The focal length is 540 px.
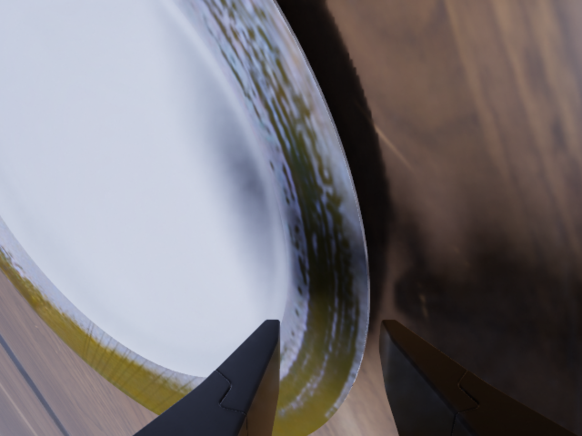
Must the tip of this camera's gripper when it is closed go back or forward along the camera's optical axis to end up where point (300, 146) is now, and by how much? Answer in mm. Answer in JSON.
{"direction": "back", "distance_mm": 22}

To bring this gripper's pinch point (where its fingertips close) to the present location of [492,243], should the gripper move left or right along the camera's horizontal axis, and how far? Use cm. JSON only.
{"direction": "right", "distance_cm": 3.8}

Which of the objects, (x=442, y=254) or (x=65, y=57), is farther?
(x=65, y=57)

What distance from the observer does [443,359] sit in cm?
12.2

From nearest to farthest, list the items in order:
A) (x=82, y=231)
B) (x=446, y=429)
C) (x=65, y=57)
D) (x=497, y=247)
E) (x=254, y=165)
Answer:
(x=446, y=429)
(x=497, y=247)
(x=254, y=165)
(x=65, y=57)
(x=82, y=231)

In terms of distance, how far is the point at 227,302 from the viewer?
21.1 cm

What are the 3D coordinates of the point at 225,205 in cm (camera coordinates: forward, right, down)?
(18.2, -2.2, -0.4)

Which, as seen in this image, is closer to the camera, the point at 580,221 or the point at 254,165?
the point at 580,221

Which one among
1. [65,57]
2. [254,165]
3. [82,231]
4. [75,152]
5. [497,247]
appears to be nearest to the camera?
[497,247]

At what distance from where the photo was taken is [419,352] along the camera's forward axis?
12.5 centimetres

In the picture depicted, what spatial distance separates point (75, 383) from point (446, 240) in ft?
1.091

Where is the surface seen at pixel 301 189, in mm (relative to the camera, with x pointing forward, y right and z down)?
(139, 3, -7)

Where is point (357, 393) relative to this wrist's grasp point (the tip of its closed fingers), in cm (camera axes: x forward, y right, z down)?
(4.2, 1.3, 3.2)

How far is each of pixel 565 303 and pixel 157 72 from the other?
13.2 cm

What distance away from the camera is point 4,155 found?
10.34 inches

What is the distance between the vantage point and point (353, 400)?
19.8cm

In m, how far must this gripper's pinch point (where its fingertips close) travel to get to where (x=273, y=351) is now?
0.029

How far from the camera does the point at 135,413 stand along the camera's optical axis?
344 millimetres

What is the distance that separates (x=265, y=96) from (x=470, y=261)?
2.62 inches

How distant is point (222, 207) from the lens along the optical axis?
0.183 metres

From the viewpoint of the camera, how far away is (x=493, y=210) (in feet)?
0.417

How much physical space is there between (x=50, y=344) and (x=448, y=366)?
33.1 centimetres

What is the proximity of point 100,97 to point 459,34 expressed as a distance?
13.1 centimetres

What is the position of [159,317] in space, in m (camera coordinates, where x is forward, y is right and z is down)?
(0.251, -0.061, 0.046)

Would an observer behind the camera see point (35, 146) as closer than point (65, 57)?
No

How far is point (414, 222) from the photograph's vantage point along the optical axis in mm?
142

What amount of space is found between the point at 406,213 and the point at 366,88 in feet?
0.113
